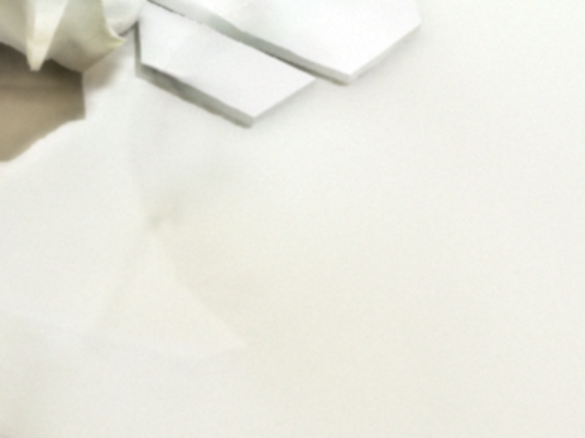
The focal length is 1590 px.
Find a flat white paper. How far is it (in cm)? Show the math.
Pixel: (227, 72)
Edges: (138, 33), (287, 103)
Size in pixels = sqrt((287 - 138)^2 + (103 - 33)^2) = 165 px
Physical size ≈ 5.4 cm
Depth = focal length * physical size / size in pixels = 1590 * 5.4 / 165 = 52.0 cm
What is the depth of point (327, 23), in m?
0.53
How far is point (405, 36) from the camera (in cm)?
54.1
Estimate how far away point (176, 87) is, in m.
0.49
